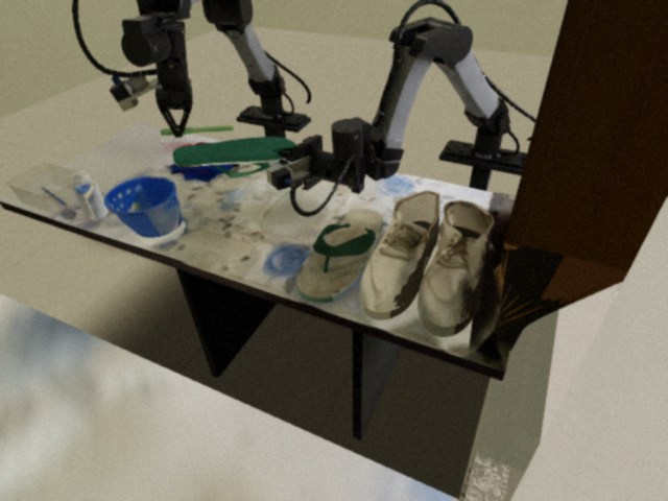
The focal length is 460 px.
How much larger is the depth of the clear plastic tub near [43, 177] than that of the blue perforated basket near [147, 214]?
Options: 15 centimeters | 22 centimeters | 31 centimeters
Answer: 22 centimeters
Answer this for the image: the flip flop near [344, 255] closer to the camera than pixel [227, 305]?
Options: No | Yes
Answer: Yes
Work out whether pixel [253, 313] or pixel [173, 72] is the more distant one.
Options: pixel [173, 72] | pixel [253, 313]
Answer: pixel [253, 313]
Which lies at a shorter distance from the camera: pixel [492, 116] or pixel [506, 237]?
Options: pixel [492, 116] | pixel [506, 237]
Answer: pixel [506, 237]
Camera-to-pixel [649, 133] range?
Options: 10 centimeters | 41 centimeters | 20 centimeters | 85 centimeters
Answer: 41 centimeters
